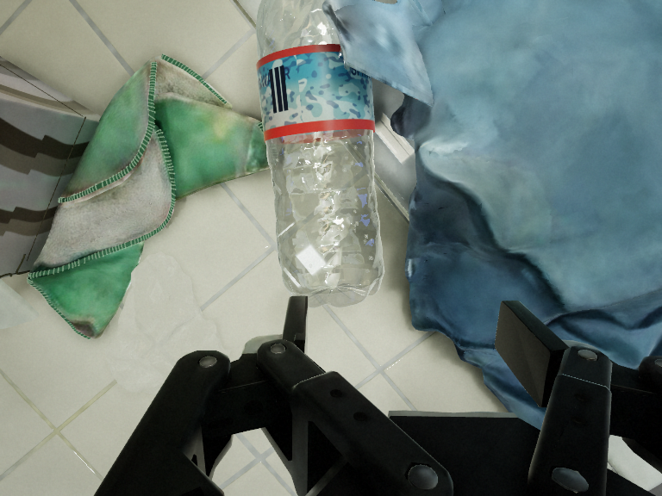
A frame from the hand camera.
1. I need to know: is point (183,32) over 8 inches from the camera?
Yes.
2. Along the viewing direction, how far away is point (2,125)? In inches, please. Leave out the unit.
7.7
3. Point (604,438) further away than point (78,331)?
No.
